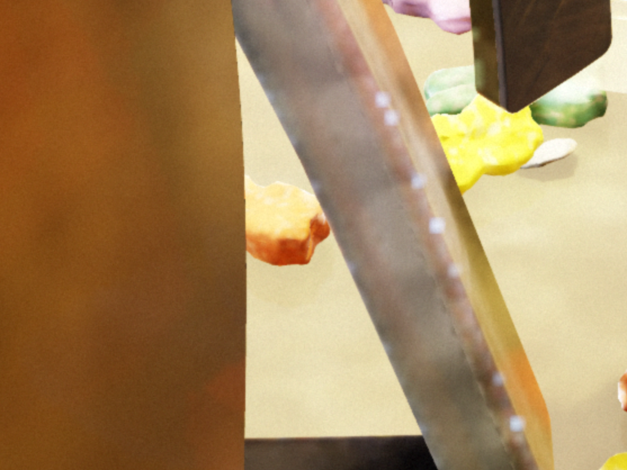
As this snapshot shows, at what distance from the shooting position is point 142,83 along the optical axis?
330mm

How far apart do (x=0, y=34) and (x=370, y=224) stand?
78 mm

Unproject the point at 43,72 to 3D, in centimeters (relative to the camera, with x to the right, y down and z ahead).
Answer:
(-2.3, -1.4, 31.8)

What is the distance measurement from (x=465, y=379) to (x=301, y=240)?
17.7cm

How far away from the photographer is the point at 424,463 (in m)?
0.423

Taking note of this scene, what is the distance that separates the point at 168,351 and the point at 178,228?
13 mm

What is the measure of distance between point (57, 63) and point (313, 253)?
25.8 cm

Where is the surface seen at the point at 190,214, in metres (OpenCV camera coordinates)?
(-0.011, -0.002, 0.343)

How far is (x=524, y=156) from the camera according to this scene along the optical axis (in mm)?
582

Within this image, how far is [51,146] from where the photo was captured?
32.2cm

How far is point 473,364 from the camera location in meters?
0.394

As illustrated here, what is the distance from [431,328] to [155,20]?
7.4cm

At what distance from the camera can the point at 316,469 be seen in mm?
423

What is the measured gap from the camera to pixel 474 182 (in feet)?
1.902

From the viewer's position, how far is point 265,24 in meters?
0.363

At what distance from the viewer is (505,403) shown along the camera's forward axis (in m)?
0.399

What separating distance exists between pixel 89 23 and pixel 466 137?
264 mm

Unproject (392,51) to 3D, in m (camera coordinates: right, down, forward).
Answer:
(0.008, -0.019, 0.382)
